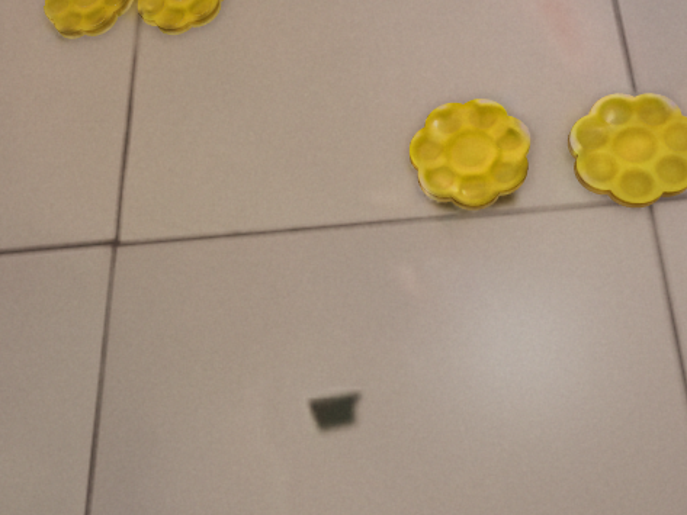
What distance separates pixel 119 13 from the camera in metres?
0.583

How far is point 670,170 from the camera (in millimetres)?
442

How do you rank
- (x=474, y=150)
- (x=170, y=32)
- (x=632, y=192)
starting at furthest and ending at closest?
(x=170, y=32), (x=474, y=150), (x=632, y=192)

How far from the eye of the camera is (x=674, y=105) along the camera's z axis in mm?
451

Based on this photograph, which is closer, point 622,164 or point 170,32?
point 622,164

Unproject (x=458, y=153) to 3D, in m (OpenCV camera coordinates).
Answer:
(0.089, -0.081, 0.474)

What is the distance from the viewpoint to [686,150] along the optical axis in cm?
44.0

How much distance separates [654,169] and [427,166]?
161mm

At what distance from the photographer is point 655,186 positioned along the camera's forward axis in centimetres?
43.4

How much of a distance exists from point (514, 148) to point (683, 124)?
0.119 metres

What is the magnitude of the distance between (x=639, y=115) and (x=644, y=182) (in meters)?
0.053

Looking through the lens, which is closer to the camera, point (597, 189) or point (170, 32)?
point (597, 189)

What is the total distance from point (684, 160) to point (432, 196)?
0.588 ft

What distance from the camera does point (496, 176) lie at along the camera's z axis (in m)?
0.462

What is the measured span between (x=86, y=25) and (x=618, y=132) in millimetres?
483

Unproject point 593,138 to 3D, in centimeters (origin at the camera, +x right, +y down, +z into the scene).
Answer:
(18.8, -9.0, 46.0)

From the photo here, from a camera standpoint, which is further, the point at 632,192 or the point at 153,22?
the point at 153,22

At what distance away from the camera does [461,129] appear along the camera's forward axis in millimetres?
474

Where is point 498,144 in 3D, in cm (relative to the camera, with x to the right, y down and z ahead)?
(11.9, -8.7, 47.0)

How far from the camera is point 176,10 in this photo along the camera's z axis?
57.0 cm

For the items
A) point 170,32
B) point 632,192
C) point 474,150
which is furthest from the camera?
point 170,32

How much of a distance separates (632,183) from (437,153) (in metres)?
0.142

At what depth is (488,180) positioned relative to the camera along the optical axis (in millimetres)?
458
